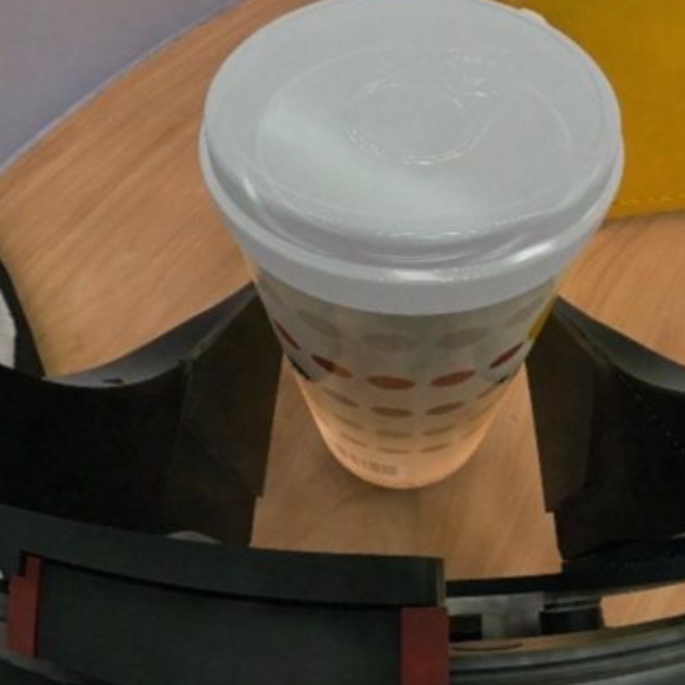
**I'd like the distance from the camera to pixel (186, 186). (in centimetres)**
26.8 centimetres.

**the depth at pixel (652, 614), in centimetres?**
15.2 centimetres.

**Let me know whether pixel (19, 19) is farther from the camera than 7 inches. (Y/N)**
Y.

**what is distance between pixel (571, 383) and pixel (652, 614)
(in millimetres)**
127 millimetres.

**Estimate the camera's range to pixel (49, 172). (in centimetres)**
28.9 centimetres.

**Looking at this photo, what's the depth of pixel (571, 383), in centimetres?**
10.0 centimetres.

